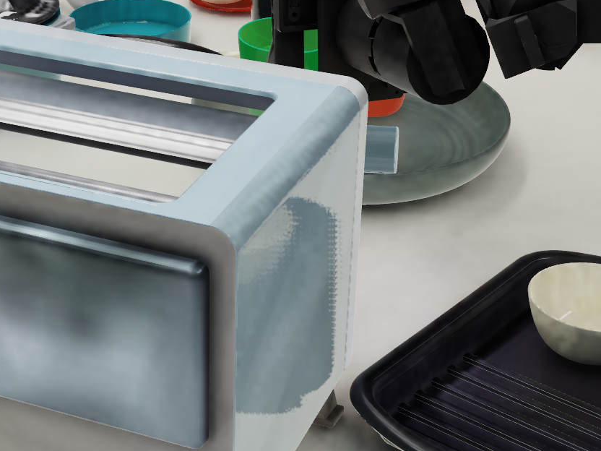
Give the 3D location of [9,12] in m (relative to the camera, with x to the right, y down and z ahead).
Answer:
(-0.231, -0.169, 1.108)

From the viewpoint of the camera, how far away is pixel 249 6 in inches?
55.31

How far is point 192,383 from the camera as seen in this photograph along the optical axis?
0.613m

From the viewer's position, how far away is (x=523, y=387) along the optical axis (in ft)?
2.738

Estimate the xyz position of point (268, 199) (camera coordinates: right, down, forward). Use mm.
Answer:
(-14, -12, 617)

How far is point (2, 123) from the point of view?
2.330 feet

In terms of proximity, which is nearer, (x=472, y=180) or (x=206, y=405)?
(x=206, y=405)

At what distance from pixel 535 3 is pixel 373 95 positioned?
16.8cm

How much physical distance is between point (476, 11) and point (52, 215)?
34.56 inches

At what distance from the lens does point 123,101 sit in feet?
2.481

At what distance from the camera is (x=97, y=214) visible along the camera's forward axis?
0.601 metres

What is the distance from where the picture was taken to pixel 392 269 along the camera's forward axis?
957 mm

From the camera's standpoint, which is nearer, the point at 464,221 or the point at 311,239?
the point at 311,239

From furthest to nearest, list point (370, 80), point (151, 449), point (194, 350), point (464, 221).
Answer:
1. point (464, 221)
2. point (370, 80)
3. point (151, 449)
4. point (194, 350)

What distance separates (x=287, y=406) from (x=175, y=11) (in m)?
0.707

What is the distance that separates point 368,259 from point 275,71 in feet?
0.862

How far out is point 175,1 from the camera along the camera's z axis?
4.652ft
